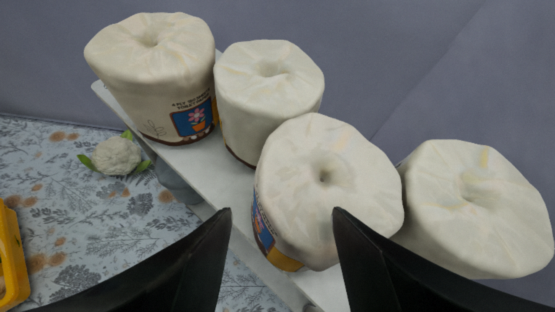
> What's the range from the camera to point (157, 80)?
7.7 inches
> I'd like the distance from the camera to the beige paper roll located at (182, 109).
9.1 inches
> How far is the white cauliflower located at (118, 153) from where the picture was taken?
22.4 inches
> What's the distance between the white cauliflower located at (118, 153) and the beige paper roll located at (182, 109)?
18.2 inches
> Which is nearer to us in this shot, point (253, 102) or point (143, 186)?
point (253, 102)
